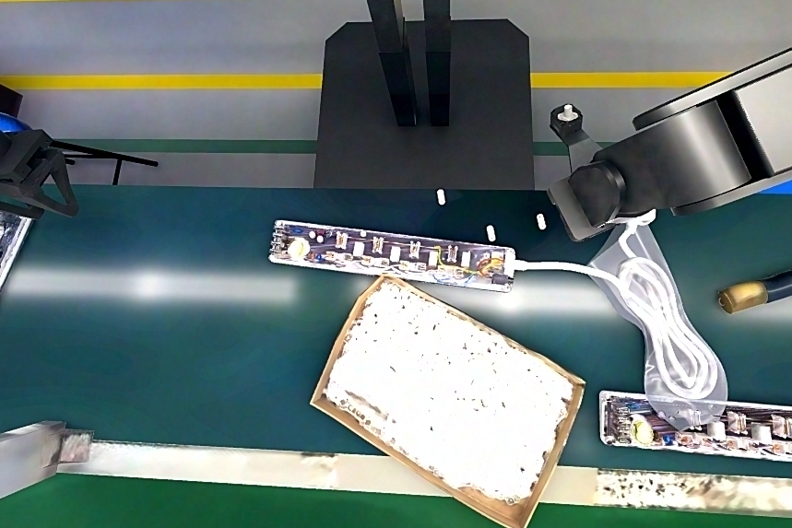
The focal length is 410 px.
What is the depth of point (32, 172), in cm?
42.4
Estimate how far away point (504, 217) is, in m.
0.586
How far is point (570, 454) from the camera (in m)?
0.516
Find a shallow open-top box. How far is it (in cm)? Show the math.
Location: (328, 366)
Opposite edges: (335, 340), (558, 459)
Size in pixels = √((558 - 335)² + (459 - 340)²) = 253 px
Actual size ≈ 31.1 cm
Depth = focal length × actual size / size in pixels = 410 × 31.1 / 253 = 50.4 cm
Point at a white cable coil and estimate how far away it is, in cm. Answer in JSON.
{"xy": [646, 297], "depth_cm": 52.8}
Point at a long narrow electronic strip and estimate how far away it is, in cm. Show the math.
Location: (465, 269)
Opposite edges: (271, 240), (513, 271)
Size in pixels = √((513 - 271)² + (271 - 240)²) = 244 px
Actual size ≈ 33.1 cm
Depth = focal length × actual size / size in pixels = 410 × 33.1 / 244 = 55.6 cm
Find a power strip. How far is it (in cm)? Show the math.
Location: (635, 429)
Opposite edges: (742, 456), (747, 402)
Size in pixels = √((747 - 742)² + (456 - 402)²) = 54 px
Actual size ≈ 6.4 cm
Depth = focal length × actual size / size in pixels = 410 × 6.4 / 54 = 48.6 cm
